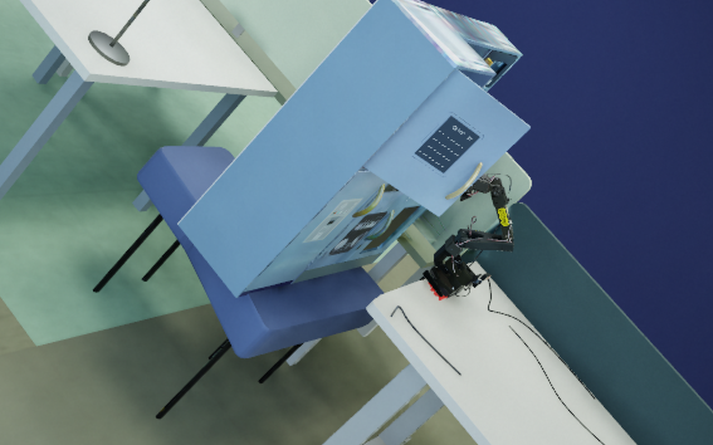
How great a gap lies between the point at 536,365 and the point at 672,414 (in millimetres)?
413

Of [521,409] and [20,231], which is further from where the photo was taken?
[20,231]

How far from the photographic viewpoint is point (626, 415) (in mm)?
2926

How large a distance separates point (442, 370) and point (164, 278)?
124.8 centimetres

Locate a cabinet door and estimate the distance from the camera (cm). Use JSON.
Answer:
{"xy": [440, 169], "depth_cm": 242.2}

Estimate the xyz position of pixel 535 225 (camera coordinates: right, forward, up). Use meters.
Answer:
(0.510, 3.001, -0.009)

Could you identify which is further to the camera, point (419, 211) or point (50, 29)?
point (419, 211)

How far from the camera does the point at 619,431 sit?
2.90 meters

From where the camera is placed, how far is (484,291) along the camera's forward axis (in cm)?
294.8

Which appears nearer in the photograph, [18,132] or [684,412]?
[684,412]

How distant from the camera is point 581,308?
296.0 cm

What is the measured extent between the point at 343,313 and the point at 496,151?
71.7 centimetres

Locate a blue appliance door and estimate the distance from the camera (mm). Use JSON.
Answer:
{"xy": [353, 239], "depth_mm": 2854}

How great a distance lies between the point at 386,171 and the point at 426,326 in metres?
0.39

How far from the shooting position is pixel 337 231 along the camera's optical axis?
8.781ft

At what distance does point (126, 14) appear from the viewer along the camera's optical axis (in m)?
2.94

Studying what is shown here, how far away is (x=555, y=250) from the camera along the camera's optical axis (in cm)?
298.1

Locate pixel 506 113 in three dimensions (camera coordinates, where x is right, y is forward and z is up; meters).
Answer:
(0.337, 2.365, 0.245)

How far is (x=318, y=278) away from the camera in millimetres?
2935
